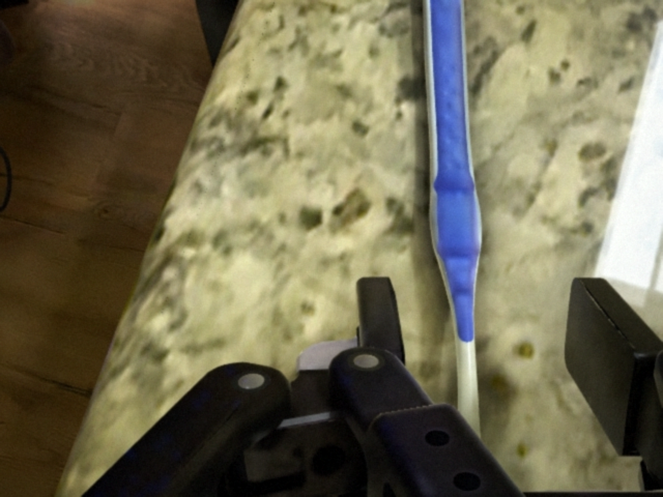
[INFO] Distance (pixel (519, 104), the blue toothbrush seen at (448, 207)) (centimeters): 4
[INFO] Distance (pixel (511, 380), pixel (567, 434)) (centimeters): 2
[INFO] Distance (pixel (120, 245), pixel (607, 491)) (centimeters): 101
